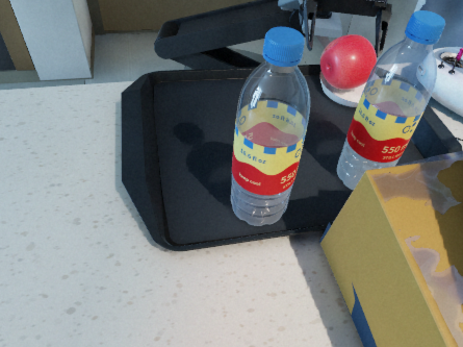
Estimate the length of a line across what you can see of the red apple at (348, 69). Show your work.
True size ≈ 7.9 cm
Edges: (348, 34), (348, 89)
Size in pixels = 89 − 34 = 55 px
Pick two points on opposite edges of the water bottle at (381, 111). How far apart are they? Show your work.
True size ≈ 6.4 cm
Edges: (358, 101), (416, 127)
Size in pixels = √((416 − 358)² + (127 − 101)²) = 64 px
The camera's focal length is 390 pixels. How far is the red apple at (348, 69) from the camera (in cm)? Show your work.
Distance = focal length × true size / size in pixels = 390 × 7.9 / 55 = 56.0 cm
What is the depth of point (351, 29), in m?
2.023
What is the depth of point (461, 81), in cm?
56.5
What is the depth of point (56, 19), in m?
1.695
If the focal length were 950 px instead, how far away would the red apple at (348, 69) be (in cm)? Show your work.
Distance = focal length × true size / size in pixels = 950 × 7.9 / 55 = 136.5 cm
